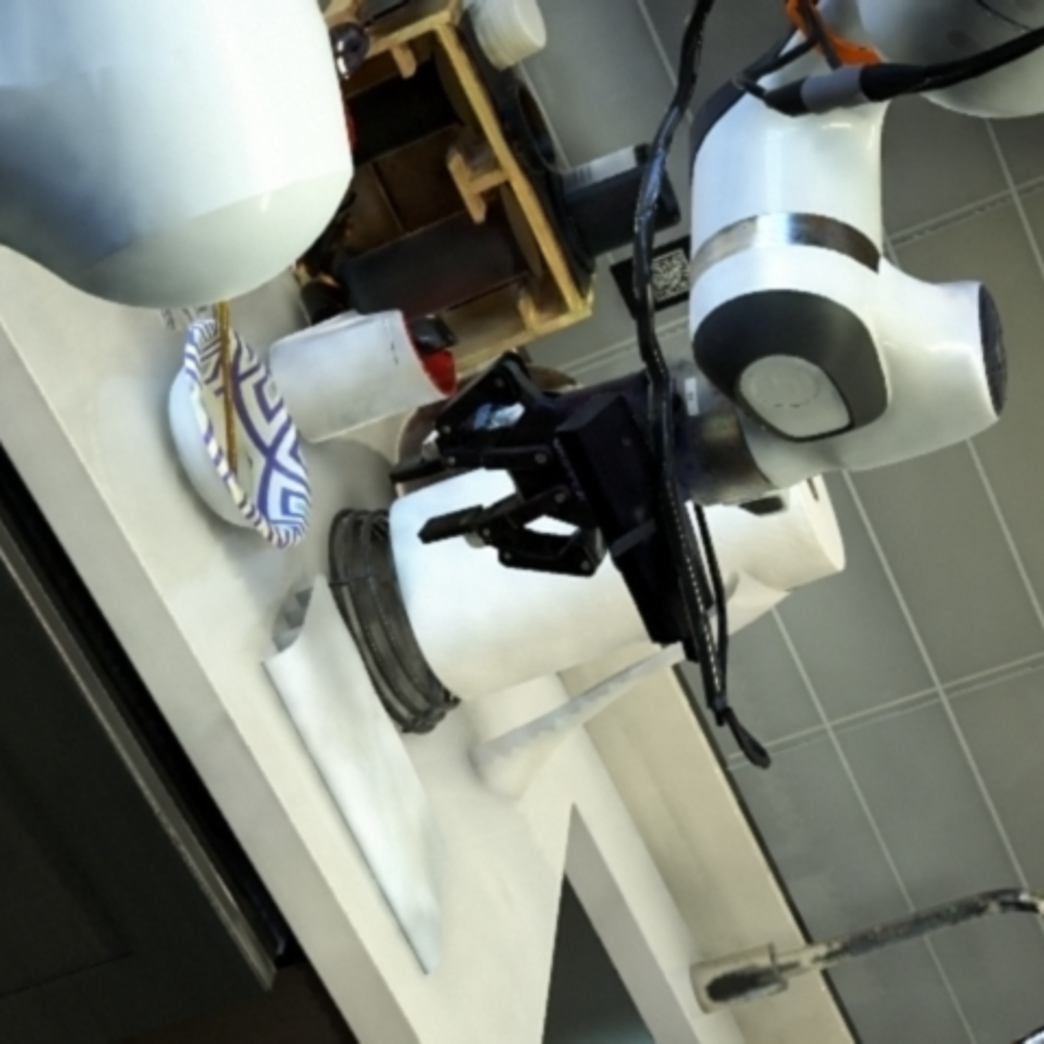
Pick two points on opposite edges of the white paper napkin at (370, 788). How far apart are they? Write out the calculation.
Actual size ≈ 24.7 cm
Edge pixels: (282, 598), (441, 940)
Size in the image = √((441 - 282)² + (940 - 598)²) = 377 px
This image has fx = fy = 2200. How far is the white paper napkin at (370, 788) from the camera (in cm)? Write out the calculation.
Depth = focal length · actual size / size in the image = 2200 · 24.7 / 377 = 144.1 cm
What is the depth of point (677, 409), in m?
1.161
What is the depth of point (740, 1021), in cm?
209.7
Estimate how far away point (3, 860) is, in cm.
130.8
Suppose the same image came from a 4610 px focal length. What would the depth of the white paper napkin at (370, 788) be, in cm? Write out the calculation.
Depth = focal length · actual size / size in the image = 4610 · 24.7 / 377 = 302.0 cm
